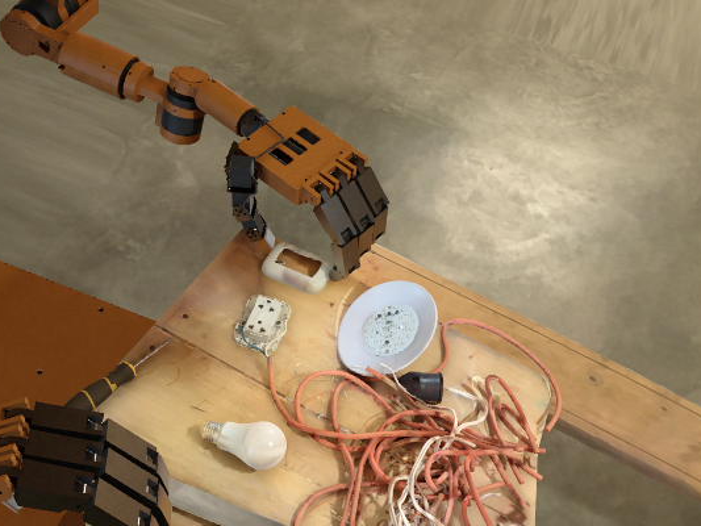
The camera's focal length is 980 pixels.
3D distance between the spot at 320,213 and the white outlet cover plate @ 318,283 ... 0.12 metres.
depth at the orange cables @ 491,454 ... 1.24 metres.
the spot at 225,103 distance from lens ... 1.45 metres.
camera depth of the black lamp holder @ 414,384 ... 1.31 metres.
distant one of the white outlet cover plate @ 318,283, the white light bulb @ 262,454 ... The white outlet cover plate.
